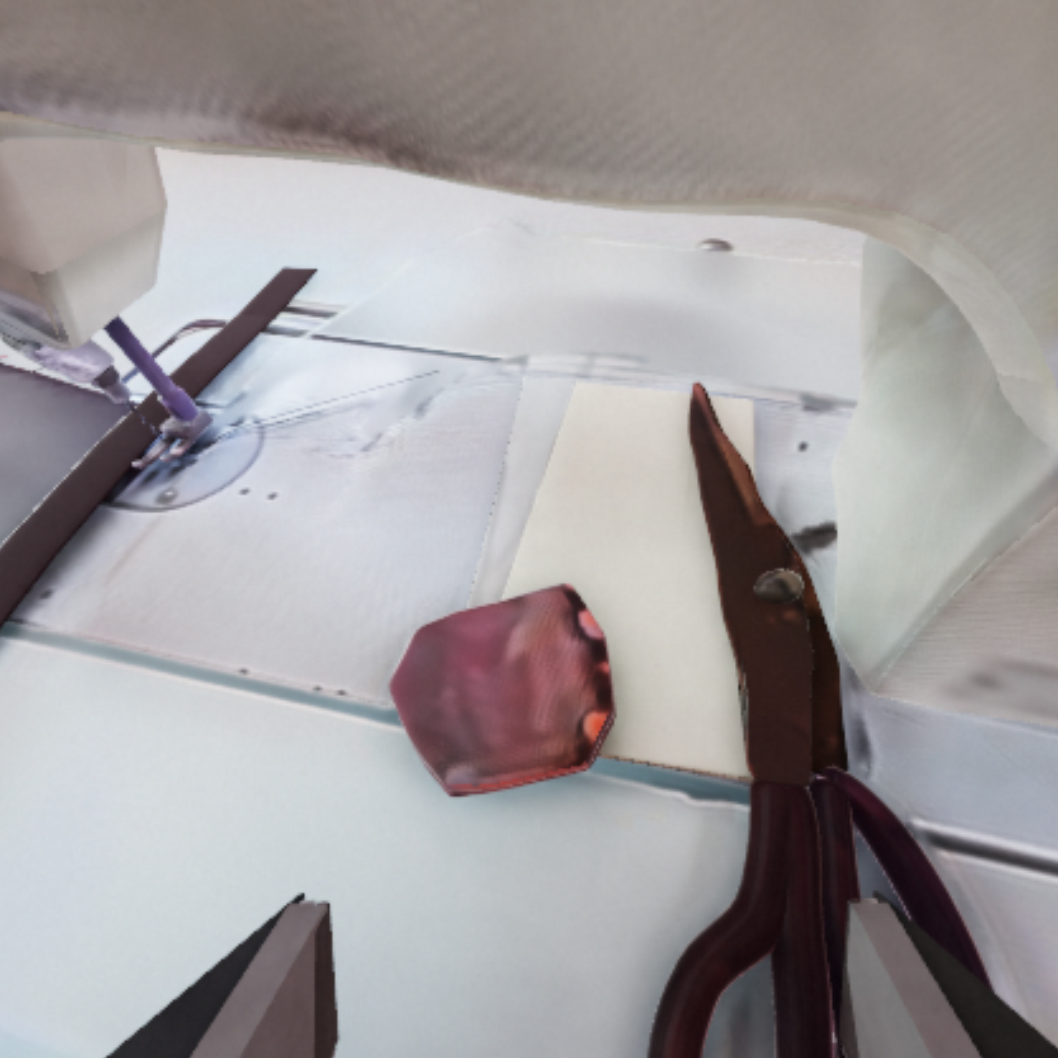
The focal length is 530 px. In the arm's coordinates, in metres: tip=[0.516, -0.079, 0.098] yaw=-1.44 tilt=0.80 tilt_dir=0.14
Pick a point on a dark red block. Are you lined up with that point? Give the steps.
Dark red block: pixel (480, 668)
Going straight down, the gripper lands at: (593, 908)
Error right in the picture ≈ -0.035 m
Error up in the picture ≈ 0.056 m
Picture right, in the arm's axes = (cos(yaw), sin(yaw)) = (cos(-1.44), sin(-1.44)) = (0.130, -0.991)
Picture up, in the arm's axes = (-sin(yaw), cos(yaw)) = (0.991, 0.130)
Move = error right × picture right + error up × picture up = -0.035 × (0.130, -0.991) + 0.056 × (0.991, 0.130) = (0.051, 0.042) m
Goal = tip + move = (0.516, -0.079) + (0.051, 0.042) = (0.567, -0.037) m
Length of the move = √(0.051² + 0.042²) = 0.066 m
Lined up (within 0.02 m)? 0.066 ≥ 0.02, so no
